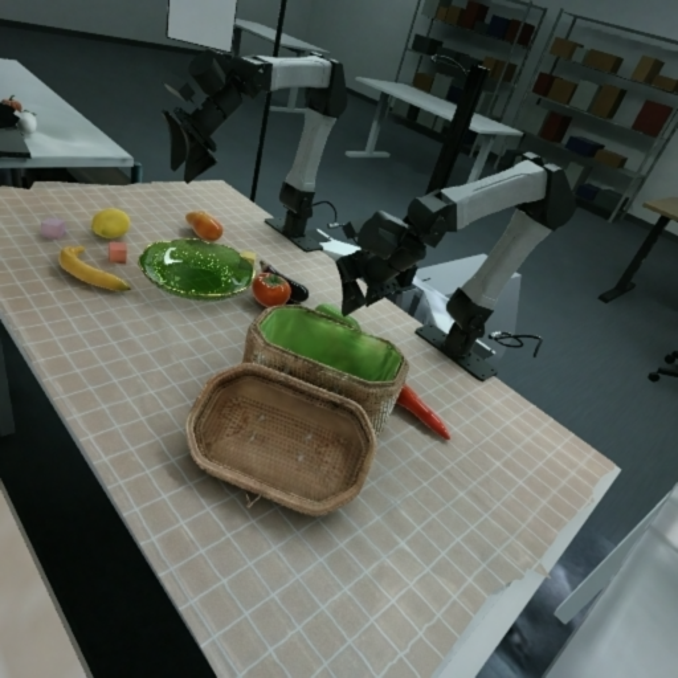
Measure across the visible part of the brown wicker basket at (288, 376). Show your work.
Real span ≈ 27.0 cm
Edges: (208, 380), (377, 447)
Span in pixels = √((377 − 208)² + (447 − 380)²) = 182 px
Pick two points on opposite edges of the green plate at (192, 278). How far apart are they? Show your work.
Real span ≈ 24.5 cm
Edges: (139, 257), (252, 282)
Span in pixels = √((252 − 139)² + (282 − 257)²) = 116 px
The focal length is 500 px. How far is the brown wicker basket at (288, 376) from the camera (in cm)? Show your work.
Depth = focal length × real span ÷ span in pixels = 500 × 27.0 ÷ 182 = 74.2 cm
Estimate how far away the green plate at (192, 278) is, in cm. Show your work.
Depth = focal length × real span ÷ span in pixels = 500 × 24.5 ÷ 116 = 105.6 cm
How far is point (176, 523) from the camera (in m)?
0.642
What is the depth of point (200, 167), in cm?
105.9
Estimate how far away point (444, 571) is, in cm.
68.3
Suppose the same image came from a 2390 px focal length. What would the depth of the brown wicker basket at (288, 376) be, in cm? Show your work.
Depth = focal length × real span ÷ span in pixels = 2390 × 27.0 ÷ 182 = 354.6 cm
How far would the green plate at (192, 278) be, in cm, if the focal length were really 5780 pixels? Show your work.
Depth = focal length × real span ÷ span in pixels = 5780 × 24.5 ÷ 116 = 1220.8 cm
